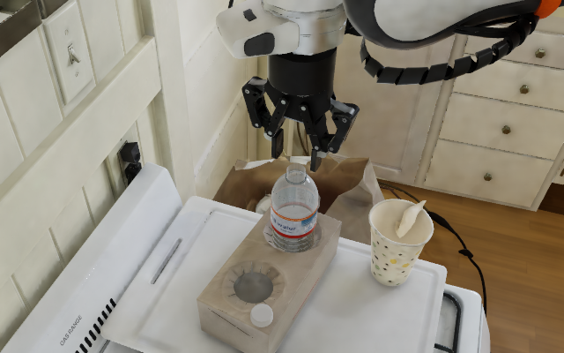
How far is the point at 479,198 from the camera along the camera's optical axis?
7.616 feet

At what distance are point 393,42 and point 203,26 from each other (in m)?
1.08

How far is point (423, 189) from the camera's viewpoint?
2.37m

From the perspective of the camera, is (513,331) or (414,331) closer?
(414,331)

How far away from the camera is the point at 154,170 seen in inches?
36.02

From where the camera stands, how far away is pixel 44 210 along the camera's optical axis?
27.36 inches

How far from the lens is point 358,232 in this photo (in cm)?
111.5

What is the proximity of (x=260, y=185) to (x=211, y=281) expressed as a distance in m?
0.60

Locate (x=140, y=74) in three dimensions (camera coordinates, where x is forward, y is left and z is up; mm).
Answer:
(865, 220, 159)

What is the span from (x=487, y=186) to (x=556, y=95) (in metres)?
0.48

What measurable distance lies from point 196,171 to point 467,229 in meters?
1.17

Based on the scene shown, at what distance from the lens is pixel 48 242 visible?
2.467ft

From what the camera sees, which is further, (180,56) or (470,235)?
(470,235)

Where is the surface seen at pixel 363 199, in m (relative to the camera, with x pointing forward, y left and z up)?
(1.107, -0.162, -0.045)

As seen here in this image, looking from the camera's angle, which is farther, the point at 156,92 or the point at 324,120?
the point at 156,92

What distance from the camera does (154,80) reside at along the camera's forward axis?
0.92 m

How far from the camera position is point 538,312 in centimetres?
194.3
